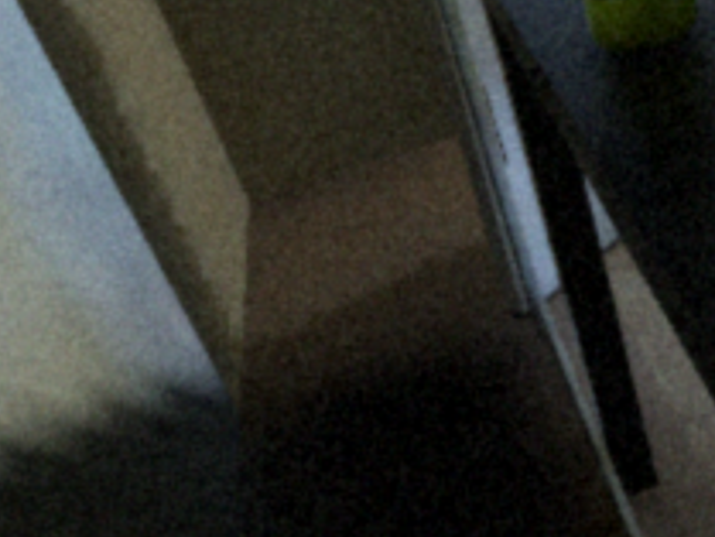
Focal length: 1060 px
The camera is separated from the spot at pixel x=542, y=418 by 4.9 feet.
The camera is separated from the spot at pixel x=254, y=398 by 5.8 feet.
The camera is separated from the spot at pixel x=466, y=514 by 4.5 feet.
